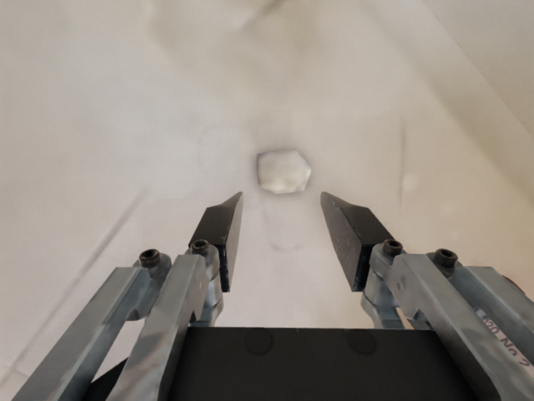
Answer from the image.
**Question:** gripper pushed 2 cm where it points... still short of the point at [299, 147]? Format: JSON
**Answer:** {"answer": true}

**Question:** Is the gripper lined up with the pale flat fragment to within 2 cm? Format: JSON
**Answer:** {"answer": true}

**Question:** Lateral shift needed to align the end effector with the point at [117, 242] in centimeters? Roughly is fine. Format: JSON Count left as positive.
**Answer:** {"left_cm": 12}

**Question:** How should the TCP move, along its own three axes, to reach the point at [313, 49] in centimeters? Roughly is fine. Format: JSON Count left and up and forward as positive.
**Answer:** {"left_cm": -2, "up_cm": 8, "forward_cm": 5}

**Question:** Is the gripper's aim off the point at [299, 147] by no more than 1.2 cm? Format: JSON
**Answer:** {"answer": false}

**Question:** What distance separates the pale flat fragment from the camera in centimeters? Roughly is fine. Format: JSON
**Answer:** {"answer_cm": 16}

**Question:** From the hand camera, give the point at [117, 242]'s vertical offset from the gripper centerline. I need it in centimeters. Roughly is fine. Format: JSON Use signs: + is up.
**Answer:** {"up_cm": -5}

